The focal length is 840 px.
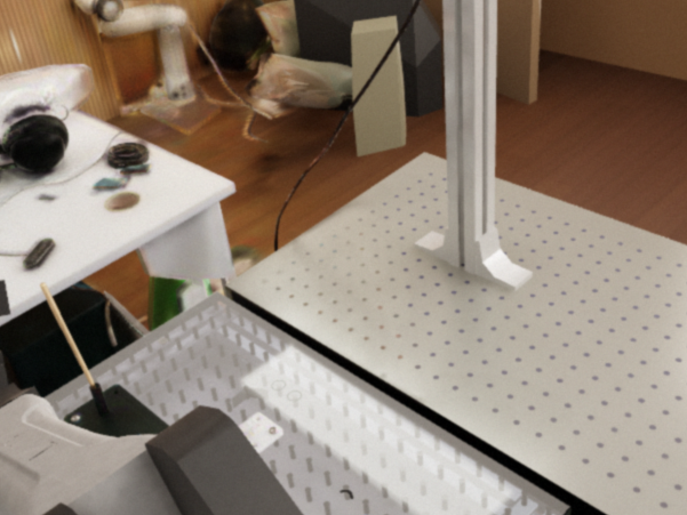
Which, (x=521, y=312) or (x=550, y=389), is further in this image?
(x=521, y=312)

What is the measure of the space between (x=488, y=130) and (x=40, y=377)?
0.976 metres

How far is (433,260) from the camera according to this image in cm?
105.1

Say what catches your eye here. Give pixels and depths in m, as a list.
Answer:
- dark rounded bar (31, 260): 1.225 m
- wooden stick (48, 296): 0.778 m

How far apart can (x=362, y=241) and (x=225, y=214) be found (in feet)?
5.330

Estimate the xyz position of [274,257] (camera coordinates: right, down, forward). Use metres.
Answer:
(-0.090, 0.000, 1.090)

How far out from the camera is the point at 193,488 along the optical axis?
28.4 centimetres

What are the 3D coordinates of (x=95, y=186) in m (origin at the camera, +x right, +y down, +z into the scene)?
(-0.420, -0.120, 1.404)

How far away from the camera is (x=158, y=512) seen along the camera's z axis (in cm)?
30.5

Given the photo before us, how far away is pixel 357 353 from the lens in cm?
92.4

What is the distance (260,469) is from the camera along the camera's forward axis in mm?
294

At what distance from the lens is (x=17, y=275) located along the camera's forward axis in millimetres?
1214

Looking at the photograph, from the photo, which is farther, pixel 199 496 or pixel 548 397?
pixel 548 397

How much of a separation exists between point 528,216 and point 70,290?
906mm

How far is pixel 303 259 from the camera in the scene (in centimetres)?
108.0

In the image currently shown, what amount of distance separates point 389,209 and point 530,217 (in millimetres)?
190

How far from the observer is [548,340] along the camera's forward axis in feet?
2.993
